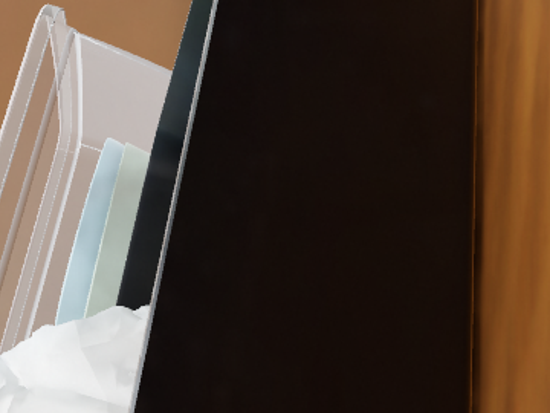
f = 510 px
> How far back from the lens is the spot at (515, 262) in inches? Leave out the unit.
2.6
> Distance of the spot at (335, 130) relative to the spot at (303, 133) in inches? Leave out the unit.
0.2
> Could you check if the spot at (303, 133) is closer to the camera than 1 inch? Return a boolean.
false
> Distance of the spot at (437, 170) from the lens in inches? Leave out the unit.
2.8
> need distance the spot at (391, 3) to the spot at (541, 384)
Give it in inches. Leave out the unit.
2.2
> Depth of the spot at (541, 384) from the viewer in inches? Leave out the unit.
2.2
